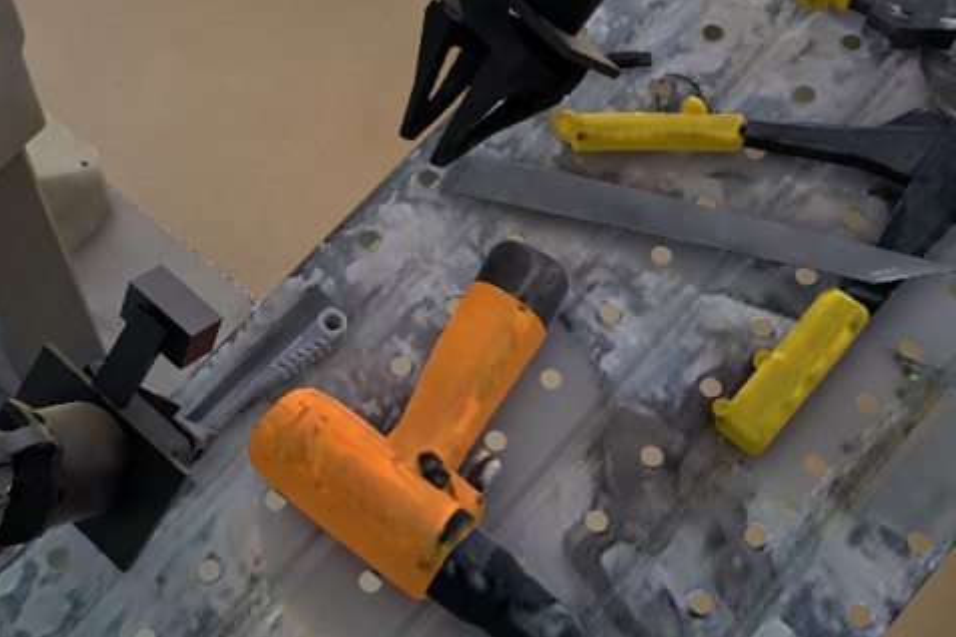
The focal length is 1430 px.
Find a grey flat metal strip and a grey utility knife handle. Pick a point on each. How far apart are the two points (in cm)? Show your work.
Grey flat metal strip: pixel (768, 247), depth ≈ 82.0 cm
Grey utility knife handle: pixel (301, 353), depth ≈ 81.8 cm
Offset across the image ≈ 27.4 cm
Depth offset = 82.0 − 81.8 = 0.2 cm
Total distance = √(offset across the image² + depth offset²) = √(27.4² + 0.2²) = 27.4 cm
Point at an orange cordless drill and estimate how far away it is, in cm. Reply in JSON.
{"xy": [425, 493], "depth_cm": 74.2}
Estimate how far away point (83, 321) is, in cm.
174.1
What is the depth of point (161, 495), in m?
0.696
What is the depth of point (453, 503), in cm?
74.7
